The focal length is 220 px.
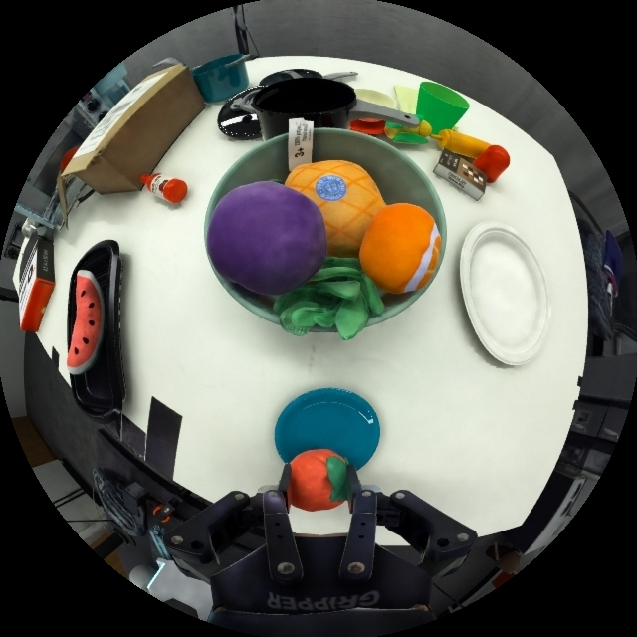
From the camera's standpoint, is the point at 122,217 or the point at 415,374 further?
the point at 122,217

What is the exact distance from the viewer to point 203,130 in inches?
9.82

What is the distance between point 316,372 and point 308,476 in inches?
3.86

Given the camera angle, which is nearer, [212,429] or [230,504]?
[230,504]

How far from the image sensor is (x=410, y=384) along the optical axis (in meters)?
0.20

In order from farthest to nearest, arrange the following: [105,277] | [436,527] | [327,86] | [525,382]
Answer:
[105,277], [525,382], [327,86], [436,527]

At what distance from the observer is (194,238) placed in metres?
0.22

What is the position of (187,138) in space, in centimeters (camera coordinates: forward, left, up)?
(24.9, 22.6, 31.1)

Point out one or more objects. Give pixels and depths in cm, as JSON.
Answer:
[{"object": "white plate", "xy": [488, 253], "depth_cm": 21.1}, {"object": "brown cardboard box", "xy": [119, 171], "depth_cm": 17.8}, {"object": "purple plush eggplant", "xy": [285, 233], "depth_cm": 8.8}]

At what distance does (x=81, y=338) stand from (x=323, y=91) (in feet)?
1.43

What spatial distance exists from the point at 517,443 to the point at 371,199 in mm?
348

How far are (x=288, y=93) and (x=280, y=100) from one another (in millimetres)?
15

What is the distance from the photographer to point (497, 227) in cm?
19.7

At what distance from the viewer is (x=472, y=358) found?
200mm

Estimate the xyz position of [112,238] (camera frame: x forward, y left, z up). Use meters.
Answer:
(0.230, 0.326, 0.127)

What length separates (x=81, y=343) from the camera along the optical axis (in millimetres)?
162

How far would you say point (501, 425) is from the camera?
0.19 metres

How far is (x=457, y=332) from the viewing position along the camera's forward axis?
0.20m
